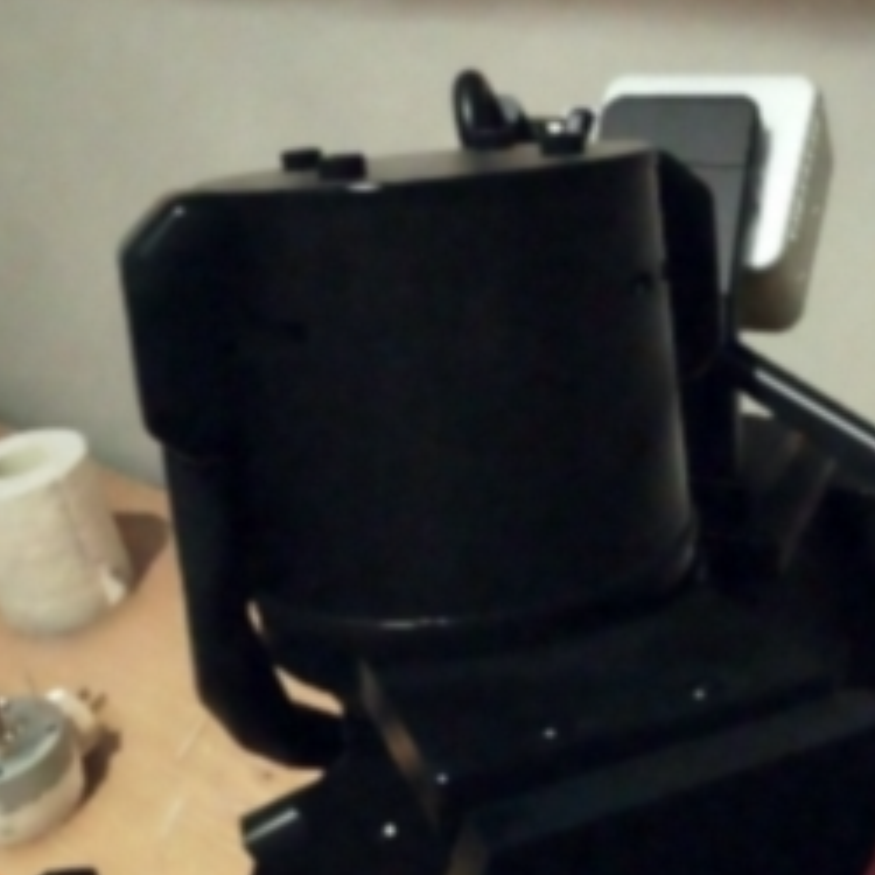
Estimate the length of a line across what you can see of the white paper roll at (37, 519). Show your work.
Physical span ≈ 12.2 cm
Edges: (8, 437), (75, 625)
Span in pixels = sqrt((75 - 8)^2 + (625 - 437)^2) = 200 px
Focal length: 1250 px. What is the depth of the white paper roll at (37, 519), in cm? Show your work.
Depth = focal length * physical span / span in pixels = 1250 * 12.2 / 200 = 76.2 cm
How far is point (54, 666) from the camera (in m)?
0.720
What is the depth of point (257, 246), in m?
0.131
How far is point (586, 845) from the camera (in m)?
0.109
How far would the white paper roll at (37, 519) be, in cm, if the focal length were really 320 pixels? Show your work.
Depth = focal length * physical span / span in pixels = 320 * 12.2 / 200 = 19.5 cm
